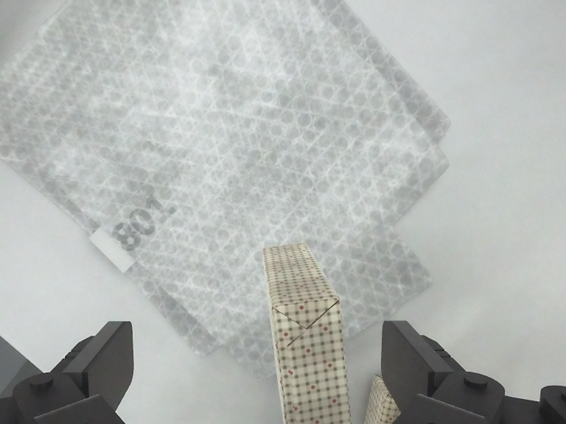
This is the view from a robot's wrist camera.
Operator: What is the full left/right, up/down, forward/back move of the jaws toward point (210, 361)?
A: right by 3.4 centimetres; up by 8.4 centimetres; forward by 14.8 centimetres
B: left by 3.4 centimetres; down by 8.4 centimetres; forward by 14.8 centimetres
C: right by 3.4 centimetres; down by 8.4 centimetres; forward by 14.8 centimetres
D: left by 3.4 centimetres; up by 8.4 centimetres; forward by 14.8 centimetres
Robot: B: left by 3.4 centimetres; down by 8.4 centimetres; forward by 14.8 centimetres
Operator: What advance is still needed to bring the fingertips level with the beige plaid box located at (316, 310)?
A: 3.5 centimetres
B: 7.6 centimetres
C: 1.6 centimetres
Robot: A: 3.5 centimetres
Operator: Say the move that gets the fingers lined up with point (547, 52).
A: right by 19.5 centimetres; down by 13.5 centimetres
B: right by 19.5 centimetres; up by 13.5 centimetres
C: left by 19.5 centimetres; up by 13.5 centimetres
D: left by 19.5 centimetres; down by 13.5 centimetres
Robot: B: right by 19.5 centimetres; up by 13.5 centimetres
Operator: How far laterally do the gripper fingers have to travel to be aligned with the beige plaid box located at (316, 310)?
A: right by 2.6 centimetres
B: left by 2.6 centimetres
Robot: A: right by 2.6 centimetres
Operator: What is the projected distance from the fingertips to point (547, 52) along the approach direction?
A: 6.7 centimetres
B: 3.0 centimetres
C: 32.4 centimetres
D: 14.7 centimetres
Robot: D: 14.7 centimetres
